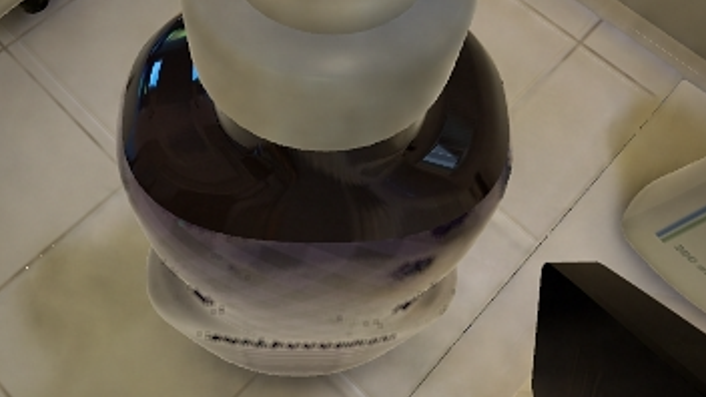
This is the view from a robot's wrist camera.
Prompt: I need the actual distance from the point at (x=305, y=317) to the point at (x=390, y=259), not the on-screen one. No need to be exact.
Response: about 1 inch

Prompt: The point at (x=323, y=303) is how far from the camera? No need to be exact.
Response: about 4 inches

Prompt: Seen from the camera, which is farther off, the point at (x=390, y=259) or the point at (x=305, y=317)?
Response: the point at (x=305, y=317)

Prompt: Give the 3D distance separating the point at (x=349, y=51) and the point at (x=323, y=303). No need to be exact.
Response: about 2 inches

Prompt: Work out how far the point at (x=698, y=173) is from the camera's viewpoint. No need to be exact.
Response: about 10 inches

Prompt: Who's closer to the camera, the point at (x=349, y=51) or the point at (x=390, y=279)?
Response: the point at (x=349, y=51)

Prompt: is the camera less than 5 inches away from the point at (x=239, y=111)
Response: yes

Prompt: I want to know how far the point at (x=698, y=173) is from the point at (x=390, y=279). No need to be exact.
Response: about 9 inches

